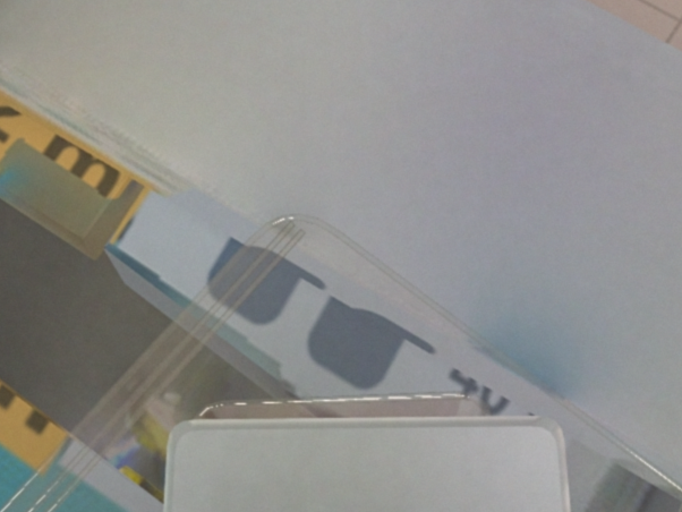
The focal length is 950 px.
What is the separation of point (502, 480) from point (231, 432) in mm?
31

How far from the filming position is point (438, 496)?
0.105 meters

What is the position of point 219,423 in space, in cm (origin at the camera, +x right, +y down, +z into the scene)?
(-1.4, 1.9, 11.0)

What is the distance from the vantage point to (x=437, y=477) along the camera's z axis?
106mm

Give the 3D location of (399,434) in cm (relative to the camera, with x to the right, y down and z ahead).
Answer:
(0.7, 2.0, 10.8)

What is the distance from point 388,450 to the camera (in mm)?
107

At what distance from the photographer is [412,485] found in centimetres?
10.6

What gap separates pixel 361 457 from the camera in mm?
107

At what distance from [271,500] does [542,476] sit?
30mm

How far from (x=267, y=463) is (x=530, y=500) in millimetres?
30

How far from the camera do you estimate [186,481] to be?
0.349 ft

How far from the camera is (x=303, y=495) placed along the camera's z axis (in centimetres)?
10.6

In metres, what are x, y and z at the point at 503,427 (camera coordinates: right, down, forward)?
(0.019, 0.020, 0.108)

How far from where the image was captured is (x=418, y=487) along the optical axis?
10.6 cm

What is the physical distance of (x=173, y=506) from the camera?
0.105 metres
